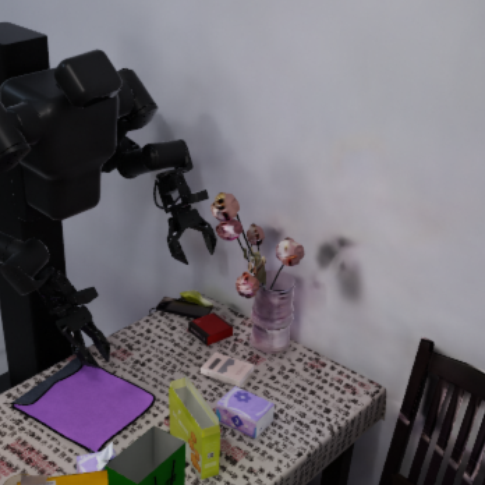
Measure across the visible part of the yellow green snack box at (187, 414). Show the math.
Actual size ≈ 23.0 cm
Opposite edges: (170, 386), (218, 463)
Size in pixels = sqrt((218 - 170)^2 + (463 - 386)^2) = 91 px
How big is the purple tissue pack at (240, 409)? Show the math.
Actual size ≈ 15.0 cm
Opposite edges: (220, 400), (270, 424)
Size in pixels = sqrt((270 - 220)^2 + (424 - 400)^2) = 55 px
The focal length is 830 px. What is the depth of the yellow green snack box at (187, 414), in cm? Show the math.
Distance from the camera = focal length * actual size / size in pixels = 830 * 23.0 / 91 = 209.8 cm
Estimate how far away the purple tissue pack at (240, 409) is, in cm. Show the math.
Distance from the camera = focal length * actual size / size in pixels = 830 * 15.0 / 55 = 226.4 cm
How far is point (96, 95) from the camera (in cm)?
204.4
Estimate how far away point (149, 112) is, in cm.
230.8
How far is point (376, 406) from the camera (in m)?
2.423
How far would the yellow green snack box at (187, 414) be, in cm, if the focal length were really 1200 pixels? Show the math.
Distance from the camera = focal length * actual size / size in pixels = 1200 * 23.0 / 91 = 303.3 cm
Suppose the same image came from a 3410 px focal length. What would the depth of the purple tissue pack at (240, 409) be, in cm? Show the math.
Distance from the camera = focal length * actual size / size in pixels = 3410 * 15.0 / 55 = 930.0 cm
